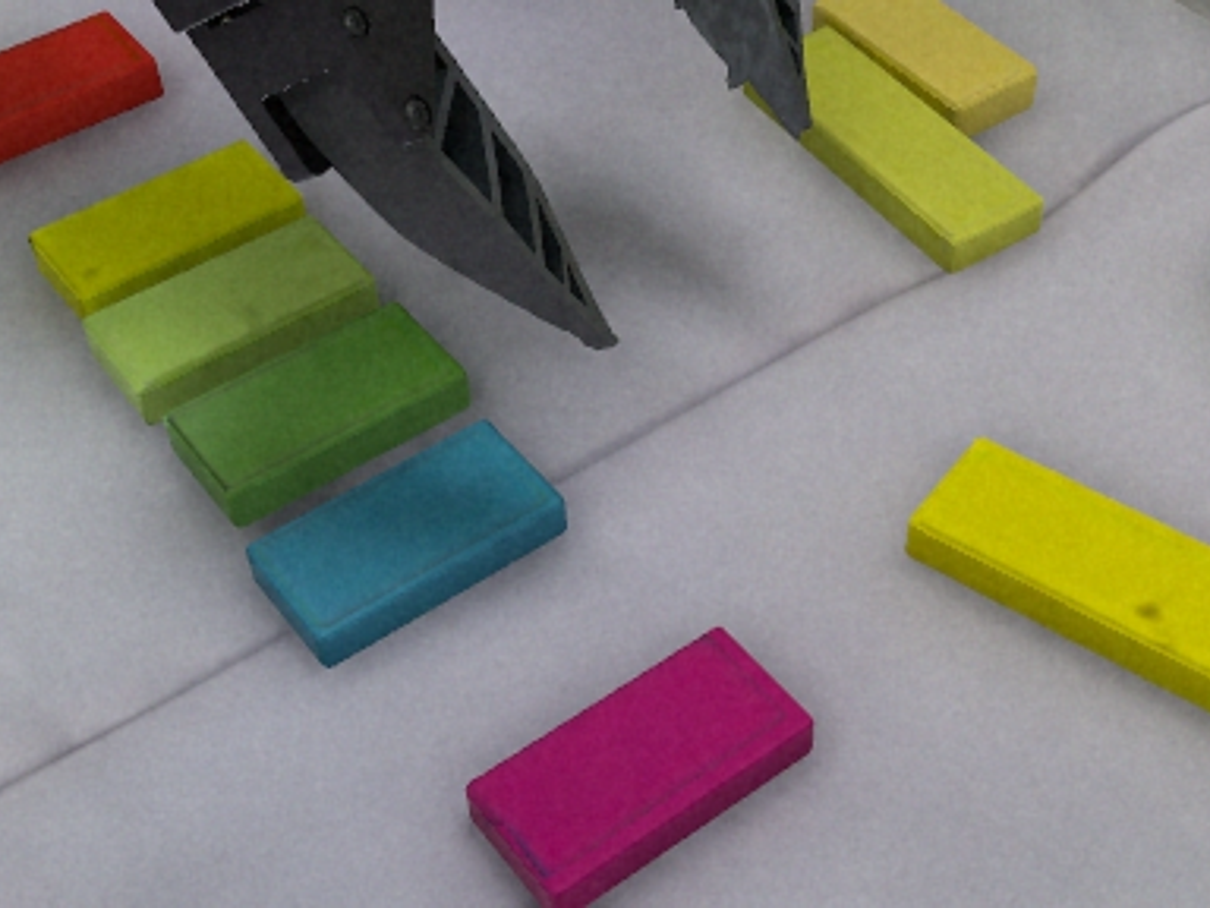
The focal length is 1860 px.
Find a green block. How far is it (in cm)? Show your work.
Location: (354, 383)
Endpoints: (192, 475), (444, 349)
Apparent size = √((444 - 192)² + (475 - 349)²) = 282 px
Real size ≈ 6.2 cm
Depth = focal length · real size / apparent size = 1860 · 6.2 / 282 = 40.9 cm
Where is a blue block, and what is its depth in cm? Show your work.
Location: (452, 531)
Endpoints: (280, 611), (533, 466)
Apparent size = √((533 - 280)² + (611 - 466)²) = 292 px
Real size ≈ 6.1 cm
Depth = focal length · real size / apparent size = 1860 · 6.1 / 292 = 38.9 cm
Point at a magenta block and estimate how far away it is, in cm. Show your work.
Location: (663, 758)
Endpoints: (504, 860), (771, 677)
Apparent size = √((771 - 504)² + (860 - 677)²) = 324 px
Real size ≈ 6.2 cm
Depth = focal length · real size / apparent size = 1860 · 6.2 / 324 = 35.6 cm
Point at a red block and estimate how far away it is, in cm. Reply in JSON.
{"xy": [42, 108], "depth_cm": 48.3}
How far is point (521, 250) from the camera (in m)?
0.326
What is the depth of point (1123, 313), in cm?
44.4
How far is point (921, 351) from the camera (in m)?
0.435
